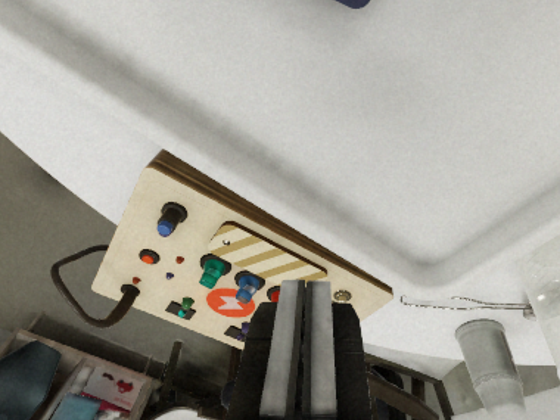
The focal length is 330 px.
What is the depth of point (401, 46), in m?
0.169
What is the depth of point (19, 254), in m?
1.434
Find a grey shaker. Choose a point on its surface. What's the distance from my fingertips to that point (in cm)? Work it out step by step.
Where the fingertips would meet: at (307, 306), depth ≈ 9.8 cm
Grey shaker: at (503, 404), depth ≈ 25.8 cm
Forward = object depth - fingertip depth = 25.8 - 9.8 = 16.0 cm
Right of the fingertips ≈ 14.5 cm
Down from the fingertips ≈ 13.1 cm
Total distance = sqrt(forward^2 + right^2 + down^2) = sqrt(16.0^2 + 14.5^2 + 13.1^2) = 25.3 cm
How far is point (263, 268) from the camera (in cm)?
23.4
